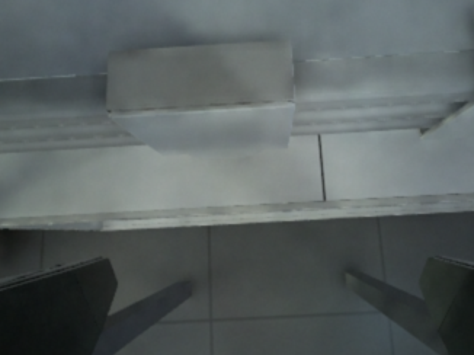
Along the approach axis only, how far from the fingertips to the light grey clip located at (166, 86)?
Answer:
43 millimetres
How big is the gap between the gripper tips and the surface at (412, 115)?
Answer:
87 millimetres
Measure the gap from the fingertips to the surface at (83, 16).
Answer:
104 millimetres
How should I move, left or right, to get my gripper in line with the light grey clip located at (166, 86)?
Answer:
left
